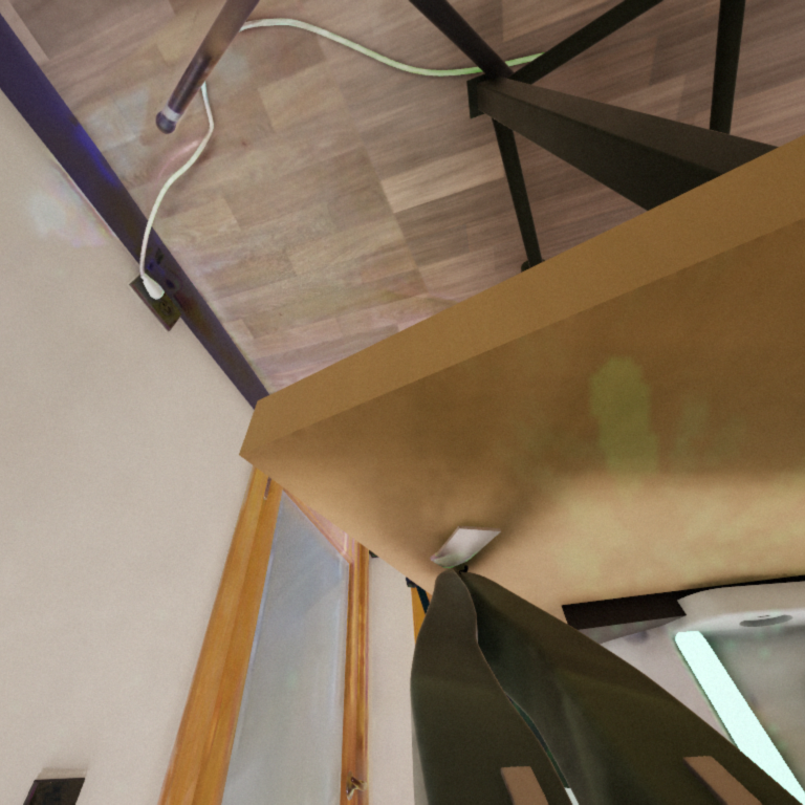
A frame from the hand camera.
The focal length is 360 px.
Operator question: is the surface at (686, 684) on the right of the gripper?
yes

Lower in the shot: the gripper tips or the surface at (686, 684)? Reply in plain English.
In the shot, the surface at (686, 684) appears lower than the gripper tips.

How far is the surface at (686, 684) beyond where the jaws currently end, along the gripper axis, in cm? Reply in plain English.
The along-axis distance from the fingertips to the surface at (686, 684) works out to 1.6cm.

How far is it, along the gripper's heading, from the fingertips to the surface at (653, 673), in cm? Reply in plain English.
Measured along the approach axis, the fingertips are short of the surface at (653, 673) by 2.9cm.

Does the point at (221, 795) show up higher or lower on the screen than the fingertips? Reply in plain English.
The point at (221, 795) is lower in the photo.

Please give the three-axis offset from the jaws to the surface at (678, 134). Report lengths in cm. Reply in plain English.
For the jaws to reach the surface at (678, 134), they need to travel 15.5cm to the right, 24.5cm up and 5.7cm forward.

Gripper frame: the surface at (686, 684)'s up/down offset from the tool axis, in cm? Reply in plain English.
In the eye-in-hand camera, the up/down gap between the gripper's aim and the surface at (686, 684) is 4.3cm down.

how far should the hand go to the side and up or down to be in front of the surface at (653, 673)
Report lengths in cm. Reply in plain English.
To aim the arm at the surface at (653, 673), jog it 9.5cm to the right and 4.6cm down.

